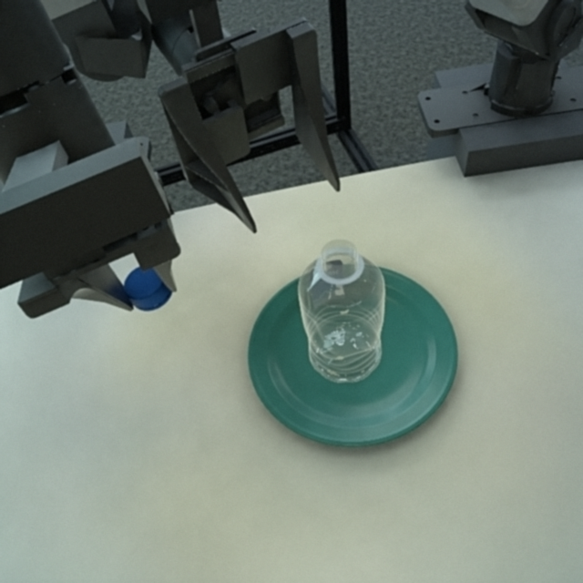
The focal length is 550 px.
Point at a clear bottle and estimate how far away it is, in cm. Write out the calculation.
Pixel: (352, 337)
Edge pixels: (300, 310), (384, 310)
Size in the image = 384 − 300 = 84 px
Actual size ≈ 5.9 cm
Depth = focal length × actual size ÷ size in the image = 550 × 5.9 ÷ 84 = 38.6 cm
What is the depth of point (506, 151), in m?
0.551
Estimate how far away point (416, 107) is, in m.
1.813
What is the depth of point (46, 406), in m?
0.474
